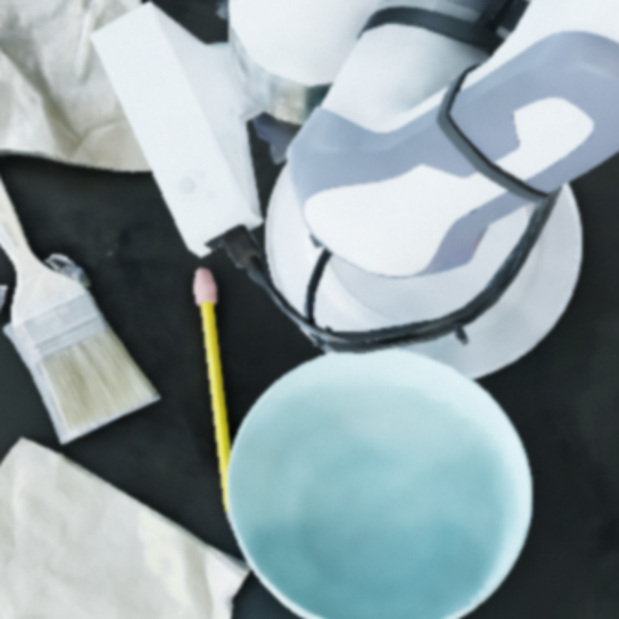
delta depth the paintbrush at <61, 327> vs the point at <509, 196> (metres)?
0.48 metres

Work out how far the point at <271, 457> is from the camera's viewpoint. (in metres)
1.85 metres

Which sits closer to the camera, the point at <470, 314> or the yellow writing implement at <205, 288>, in this frame?
the point at <470, 314>

how far is the teal bowl at <413, 533> from the paintbrush at <61, 327> in real life
(in metres)
0.24 metres

If I'm looking through this camera, how far away is the teal bowl at <413, 533> (metres)?
1.85 metres

Quick check: how far is the point at <527, 315> from the yellow writing implement at <205, 288> (metres)?
0.19 metres

How far away does the point at <91, 397> sit from the point where this was shot (metres)?
1.87 metres

